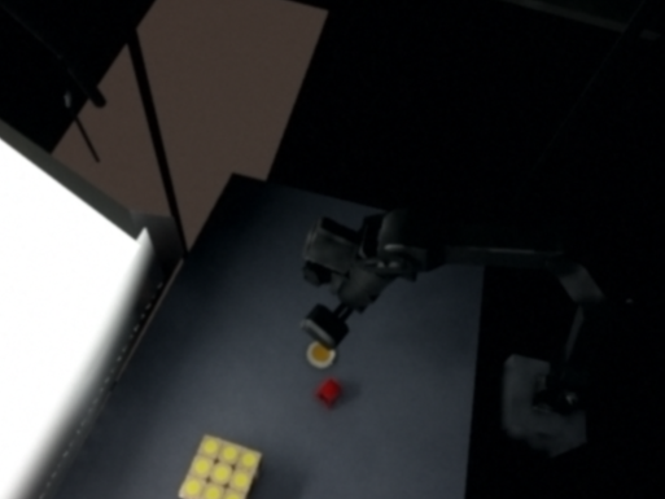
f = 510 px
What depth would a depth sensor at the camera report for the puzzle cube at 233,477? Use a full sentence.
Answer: Measured from the camera, the puzzle cube at 233,477 is 0.69 m away.
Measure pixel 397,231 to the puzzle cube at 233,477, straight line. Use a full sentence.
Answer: The straight-line distance between pixel 397,231 and the puzzle cube at 233,477 is 0.41 m.
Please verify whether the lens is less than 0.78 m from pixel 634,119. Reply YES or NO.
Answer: NO
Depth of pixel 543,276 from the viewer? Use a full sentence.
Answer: Seen from the camera, pixel 543,276 lies at a depth of 1.99 m.
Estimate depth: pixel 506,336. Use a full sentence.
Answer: The distance from the camera to pixel 506,336 is 1.82 m.
